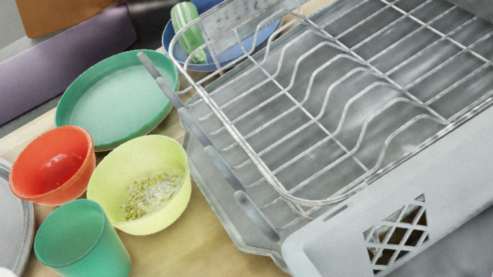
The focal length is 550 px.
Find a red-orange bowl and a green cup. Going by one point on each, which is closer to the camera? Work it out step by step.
Red-orange bowl: pixel (67, 175), depth ≈ 71.0 cm
Green cup: pixel (67, 250), depth ≈ 57.6 cm
Comparison: 57.6 < 71.0
Closer to the camera: green cup
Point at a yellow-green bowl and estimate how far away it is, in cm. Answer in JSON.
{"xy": [114, 171], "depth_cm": 65.0}
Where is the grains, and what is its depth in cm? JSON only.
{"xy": [132, 219], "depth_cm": 62.4}
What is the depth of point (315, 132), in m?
0.594
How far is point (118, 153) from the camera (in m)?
0.648
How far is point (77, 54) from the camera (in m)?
2.347
